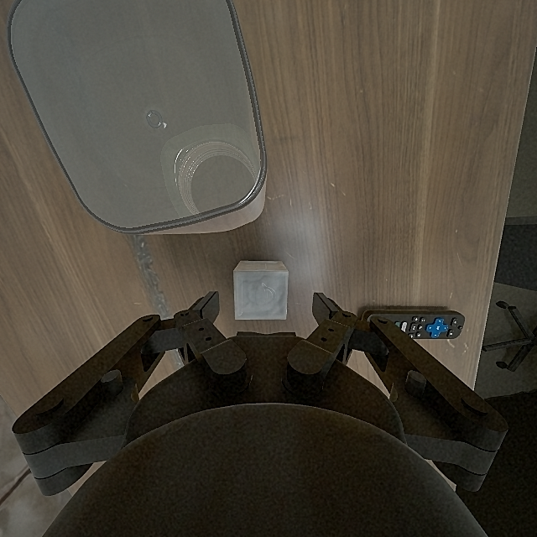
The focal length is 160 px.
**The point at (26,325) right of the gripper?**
no

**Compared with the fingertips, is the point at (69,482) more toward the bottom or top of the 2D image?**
bottom

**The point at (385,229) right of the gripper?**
yes

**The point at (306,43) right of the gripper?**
yes

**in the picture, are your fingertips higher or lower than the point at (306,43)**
lower

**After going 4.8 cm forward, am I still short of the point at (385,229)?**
yes

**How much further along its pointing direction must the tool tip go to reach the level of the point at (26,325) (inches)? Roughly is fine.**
around 2 in

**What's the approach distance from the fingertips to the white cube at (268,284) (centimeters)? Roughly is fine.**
around 1 cm

